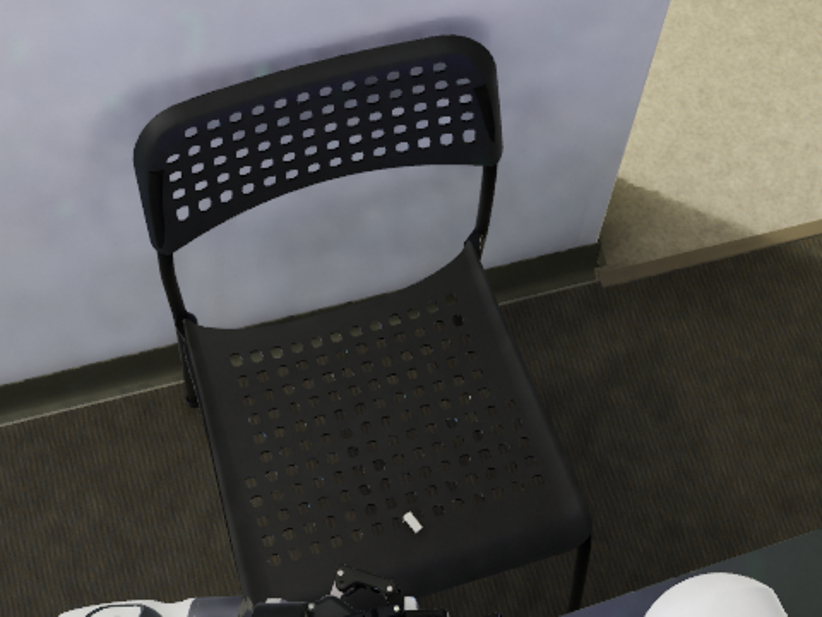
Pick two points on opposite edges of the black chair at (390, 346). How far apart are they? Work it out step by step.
Physical size: about 35.4 cm
Edges: (187, 390), (506, 322)
Size in the image = sqrt((506 - 187)^2 + (390 - 322)^2) = 326 px
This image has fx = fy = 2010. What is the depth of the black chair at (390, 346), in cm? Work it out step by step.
Distance from the camera = focal length * physical size / size in the image = 2010 * 35.4 / 326 = 218.3 cm
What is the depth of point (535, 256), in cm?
261.8
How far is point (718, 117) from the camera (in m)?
2.817
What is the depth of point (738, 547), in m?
2.563
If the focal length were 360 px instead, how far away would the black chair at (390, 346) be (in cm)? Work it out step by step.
Distance from the camera = focal length * physical size / size in the image = 360 * 35.4 / 326 = 39.1 cm
